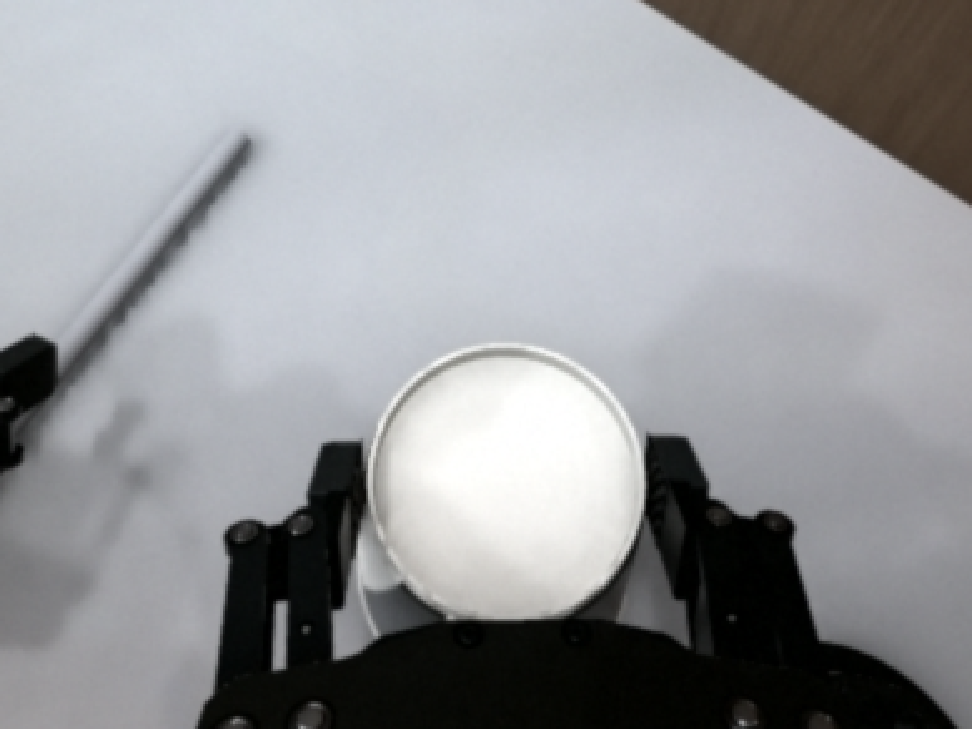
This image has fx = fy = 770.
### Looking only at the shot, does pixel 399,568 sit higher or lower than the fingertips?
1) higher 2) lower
2)

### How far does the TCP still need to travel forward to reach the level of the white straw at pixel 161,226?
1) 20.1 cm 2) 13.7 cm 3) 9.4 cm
2)

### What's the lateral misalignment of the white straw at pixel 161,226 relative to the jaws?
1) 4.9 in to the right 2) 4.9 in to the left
2)

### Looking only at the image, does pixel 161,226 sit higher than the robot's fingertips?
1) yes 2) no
1)

